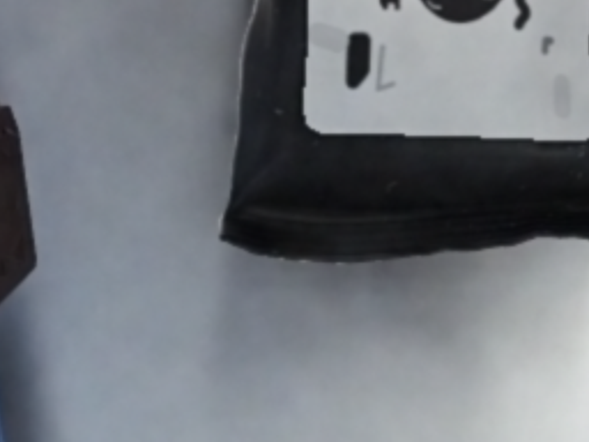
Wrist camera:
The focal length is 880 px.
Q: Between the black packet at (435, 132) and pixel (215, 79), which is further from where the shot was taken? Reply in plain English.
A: Pixel (215, 79) is further.
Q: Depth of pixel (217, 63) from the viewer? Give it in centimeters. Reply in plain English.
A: 20.0 centimeters, roughly.
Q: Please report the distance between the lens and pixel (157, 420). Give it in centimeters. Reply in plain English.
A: Around 21.2 centimeters.
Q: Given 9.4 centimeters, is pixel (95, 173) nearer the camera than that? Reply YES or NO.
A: NO.
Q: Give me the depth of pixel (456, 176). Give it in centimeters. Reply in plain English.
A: The camera is 16.2 centimeters from pixel (456, 176).
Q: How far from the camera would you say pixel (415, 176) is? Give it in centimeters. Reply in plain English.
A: It's about 16.3 centimeters away.
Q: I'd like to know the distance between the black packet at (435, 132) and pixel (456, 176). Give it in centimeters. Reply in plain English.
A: About 1.0 centimeters apart.
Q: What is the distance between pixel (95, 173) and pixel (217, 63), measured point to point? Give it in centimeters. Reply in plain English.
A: My estimate is 3.7 centimeters.
